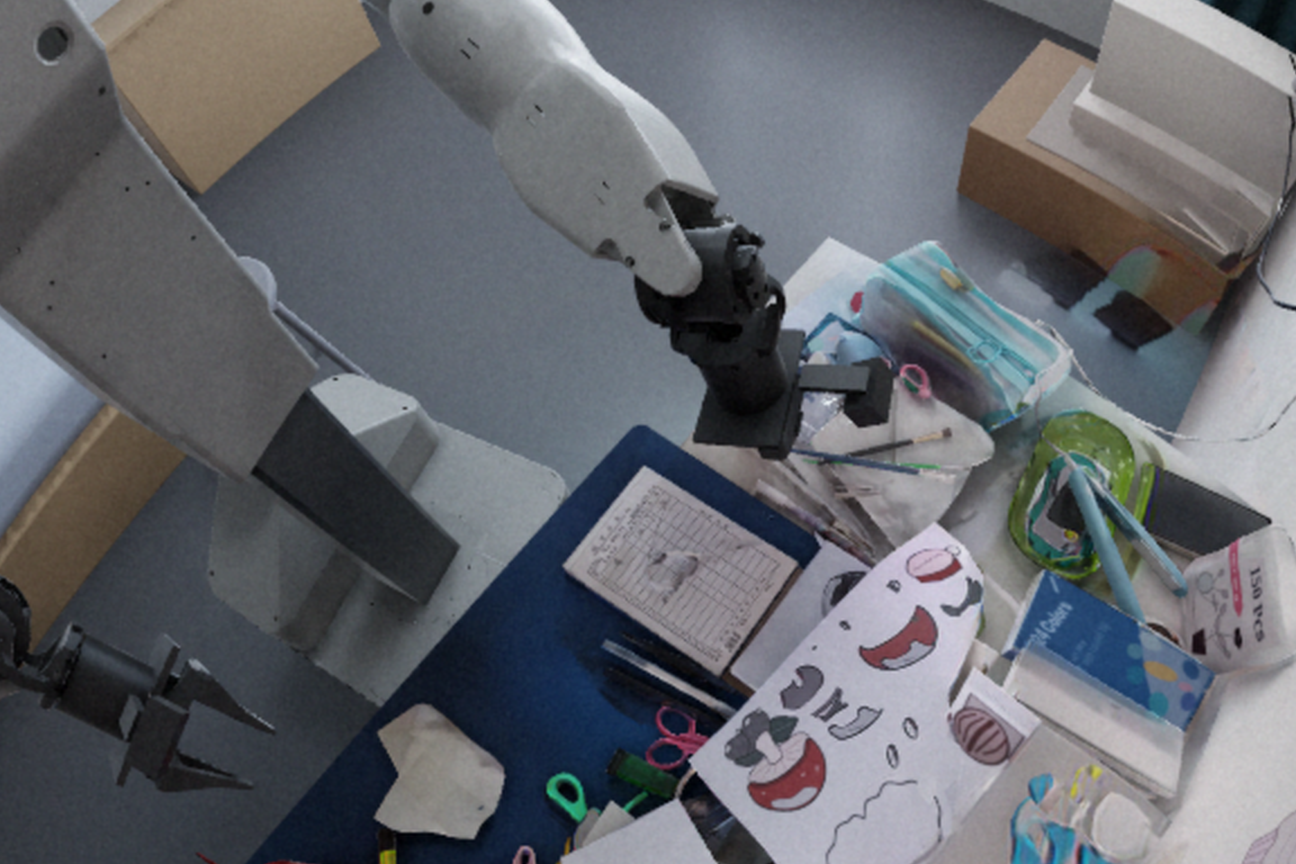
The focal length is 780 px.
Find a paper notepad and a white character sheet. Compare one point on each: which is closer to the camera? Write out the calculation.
Paper notepad: pixel (637, 550), depth ~ 70.3 cm
White character sheet: pixel (824, 716), depth ~ 55.8 cm
Depths: 55.8 < 70.3
Closer to the camera: white character sheet
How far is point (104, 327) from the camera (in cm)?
56.1
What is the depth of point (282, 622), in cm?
119.0
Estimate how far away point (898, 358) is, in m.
0.71
